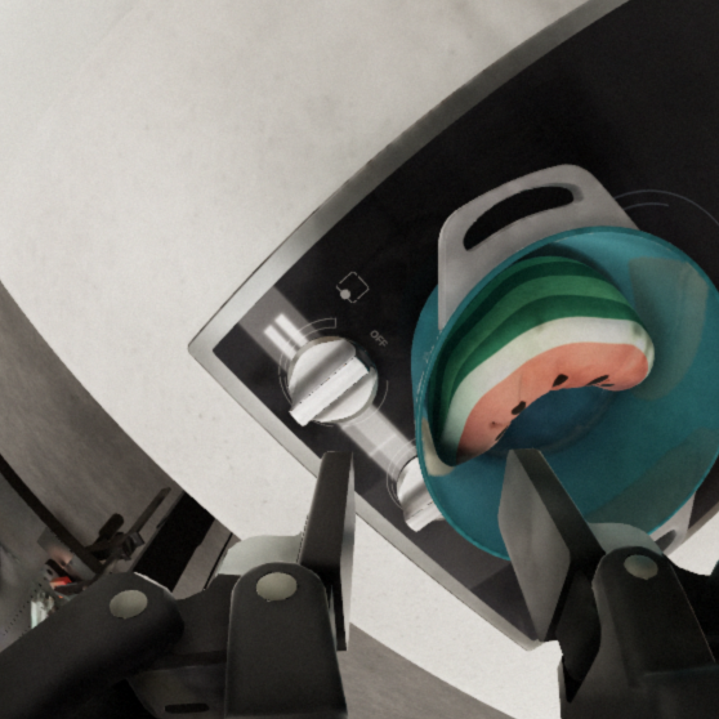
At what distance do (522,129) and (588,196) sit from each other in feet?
0.30

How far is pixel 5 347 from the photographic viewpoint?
1.17 meters

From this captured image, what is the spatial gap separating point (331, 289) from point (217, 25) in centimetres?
14.8

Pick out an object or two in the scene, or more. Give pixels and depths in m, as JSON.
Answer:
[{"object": "stove knob", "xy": [313, 382], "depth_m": 0.193}]

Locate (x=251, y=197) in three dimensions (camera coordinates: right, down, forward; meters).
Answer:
(-0.049, -0.074, 0.187)

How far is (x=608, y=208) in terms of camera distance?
3.98 inches

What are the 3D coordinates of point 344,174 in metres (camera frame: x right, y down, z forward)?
(-0.007, -0.082, 0.182)

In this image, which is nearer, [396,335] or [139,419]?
[396,335]

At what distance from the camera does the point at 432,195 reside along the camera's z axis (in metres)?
0.18

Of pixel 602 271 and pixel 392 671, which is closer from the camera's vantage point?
pixel 602 271

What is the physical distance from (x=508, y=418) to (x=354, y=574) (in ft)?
0.48

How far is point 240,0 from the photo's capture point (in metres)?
0.16

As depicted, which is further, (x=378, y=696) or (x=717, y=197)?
(x=378, y=696)

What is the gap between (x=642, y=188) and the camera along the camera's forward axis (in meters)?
0.17

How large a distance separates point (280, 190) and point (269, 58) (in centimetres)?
6.7

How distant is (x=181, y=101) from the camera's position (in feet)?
0.57

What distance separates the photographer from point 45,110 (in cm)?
17.6

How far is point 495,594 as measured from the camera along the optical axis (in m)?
0.23
